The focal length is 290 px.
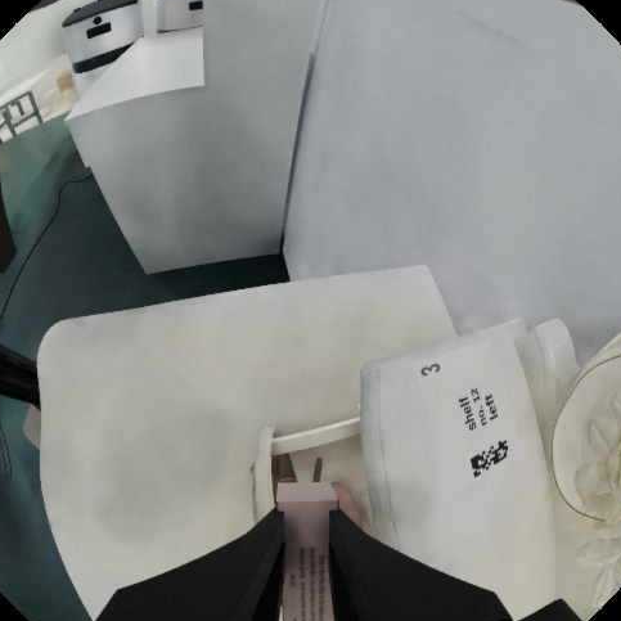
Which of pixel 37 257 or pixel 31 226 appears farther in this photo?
pixel 31 226

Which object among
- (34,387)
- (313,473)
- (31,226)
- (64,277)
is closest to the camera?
(313,473)

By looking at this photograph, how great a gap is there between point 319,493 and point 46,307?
57.62 inches

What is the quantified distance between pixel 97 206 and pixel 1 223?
5.206 feet

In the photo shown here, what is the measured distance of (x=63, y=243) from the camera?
3.453 feet

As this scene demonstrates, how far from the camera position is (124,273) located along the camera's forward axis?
1.048 metres

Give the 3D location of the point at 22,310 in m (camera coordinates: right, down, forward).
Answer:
(-1.387, -0.010, 0.872)

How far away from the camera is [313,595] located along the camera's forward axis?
0.220ft

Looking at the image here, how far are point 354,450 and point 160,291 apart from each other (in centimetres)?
107.8

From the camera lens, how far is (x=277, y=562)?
66mm

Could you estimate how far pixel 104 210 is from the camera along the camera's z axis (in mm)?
1171

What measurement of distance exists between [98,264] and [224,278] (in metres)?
0.631

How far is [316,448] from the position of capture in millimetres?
195

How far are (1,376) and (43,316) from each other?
29.69 inches

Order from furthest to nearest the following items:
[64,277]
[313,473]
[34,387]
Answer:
[64,277]
[34,387]
[313,473]

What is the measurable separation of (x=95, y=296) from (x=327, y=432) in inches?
49.15

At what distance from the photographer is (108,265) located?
1049mm

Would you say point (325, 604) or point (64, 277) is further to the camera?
point (64, 277)

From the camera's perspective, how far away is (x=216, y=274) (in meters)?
1.115

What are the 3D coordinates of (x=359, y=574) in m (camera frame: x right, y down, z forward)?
(0.009, 0.049, 0.036)

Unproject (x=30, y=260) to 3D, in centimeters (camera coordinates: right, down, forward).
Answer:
(-149.1, -27.8, 97.8)

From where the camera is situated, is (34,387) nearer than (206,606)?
No

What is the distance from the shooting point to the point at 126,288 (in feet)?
3.352
